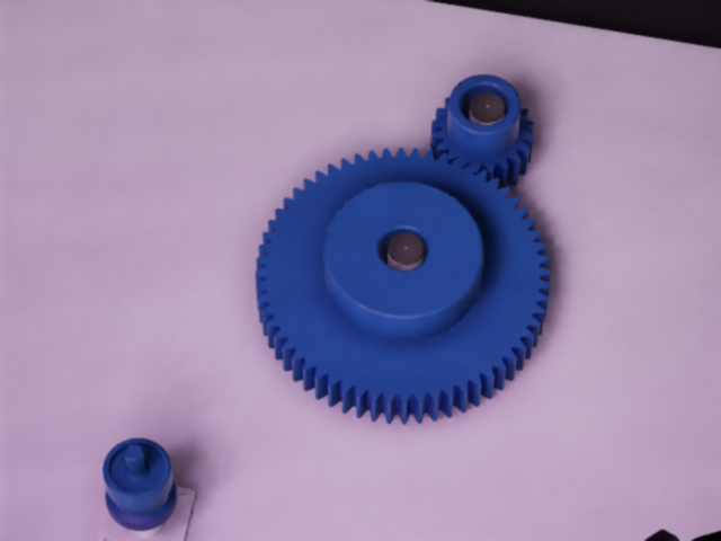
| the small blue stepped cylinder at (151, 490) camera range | 55.8 centimetres |
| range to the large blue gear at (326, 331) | 59.5 centimetres |
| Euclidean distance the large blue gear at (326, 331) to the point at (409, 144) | 5.7 centimetres |
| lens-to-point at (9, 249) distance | 61.6 centimetres |
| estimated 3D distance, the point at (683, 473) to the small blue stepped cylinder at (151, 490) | 11.3 centimetres |
